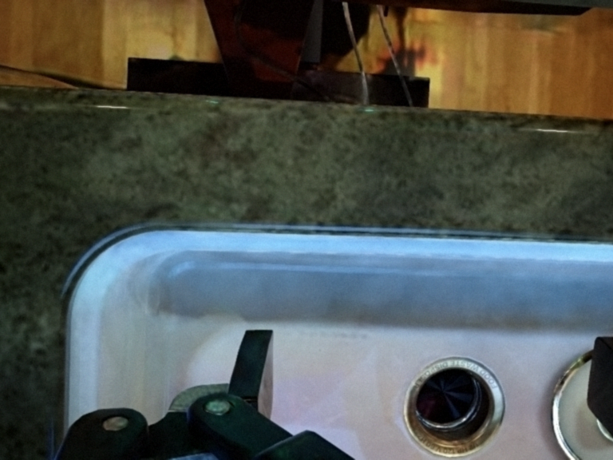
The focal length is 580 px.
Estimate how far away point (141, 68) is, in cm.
113.9
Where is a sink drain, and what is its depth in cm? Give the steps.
Position in the image: (456, 421)
Edge pixels: (403, 406), (504, 406)
Apparent size = 504 − 403 = 101 px
Real size ≈ 11.5 cm
Distance from the camera = focal length × real size / apparent size = 580 × 11.5 / 101 = 66.0 cm
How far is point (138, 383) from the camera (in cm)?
57.5
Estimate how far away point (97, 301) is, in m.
0.437
